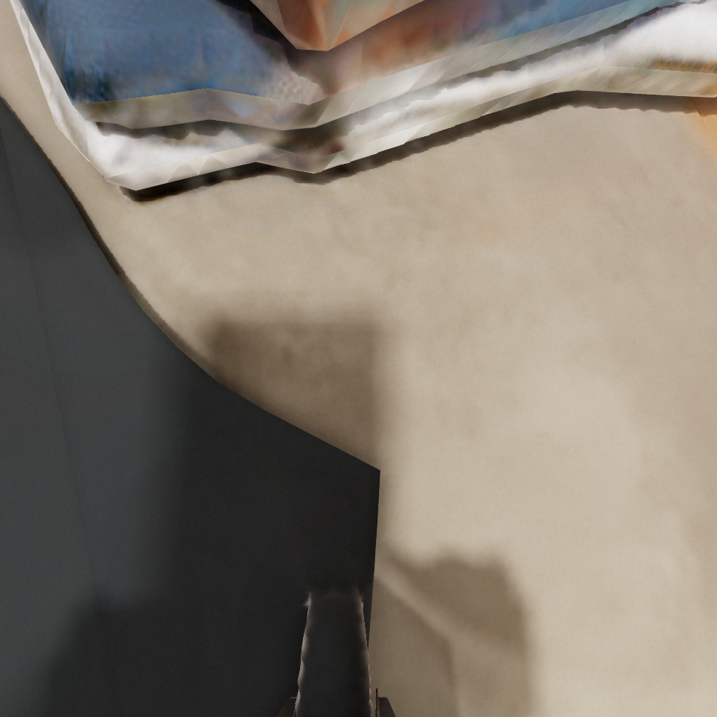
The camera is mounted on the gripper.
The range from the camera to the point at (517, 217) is 16 centimeters.
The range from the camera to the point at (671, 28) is 14 centimeters.
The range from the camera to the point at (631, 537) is 13 centimeters.
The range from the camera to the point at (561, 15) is 12 centimeters.
